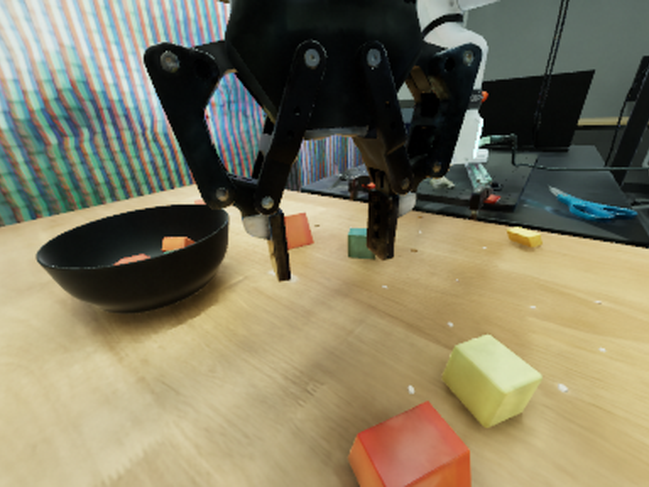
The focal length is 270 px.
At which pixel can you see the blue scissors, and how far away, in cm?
[594,208], 46.0 cm

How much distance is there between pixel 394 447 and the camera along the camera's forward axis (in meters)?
0.118

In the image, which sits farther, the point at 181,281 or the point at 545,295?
the point at 545,295

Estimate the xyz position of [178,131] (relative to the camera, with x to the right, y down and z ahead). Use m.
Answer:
(-0.054, -0.041, 0.097)

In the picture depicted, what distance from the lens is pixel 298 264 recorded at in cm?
33.1

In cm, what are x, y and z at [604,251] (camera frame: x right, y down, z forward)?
(32.5, 0.9, 34.5)

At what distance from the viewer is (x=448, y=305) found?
0.257 meters

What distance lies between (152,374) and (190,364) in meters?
0.025

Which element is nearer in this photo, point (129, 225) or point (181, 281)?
point (181, 281)

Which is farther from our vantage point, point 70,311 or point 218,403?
point 70,311

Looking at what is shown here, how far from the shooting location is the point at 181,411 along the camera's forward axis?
0.540 feet

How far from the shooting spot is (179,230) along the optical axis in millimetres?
354

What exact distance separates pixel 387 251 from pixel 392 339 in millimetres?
96

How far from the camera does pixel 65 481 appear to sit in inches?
5.16

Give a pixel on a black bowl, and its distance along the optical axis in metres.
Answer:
(87, 254), 0.286 metres

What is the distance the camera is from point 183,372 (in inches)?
7.49

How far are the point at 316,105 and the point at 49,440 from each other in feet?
0.768

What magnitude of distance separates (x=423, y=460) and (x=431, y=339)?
0.114 metres

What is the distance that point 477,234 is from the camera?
40.0 cm

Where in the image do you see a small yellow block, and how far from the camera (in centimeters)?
(536, 240), 35.2 centimeters

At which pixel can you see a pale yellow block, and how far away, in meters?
(485, 367), 0.159 meters
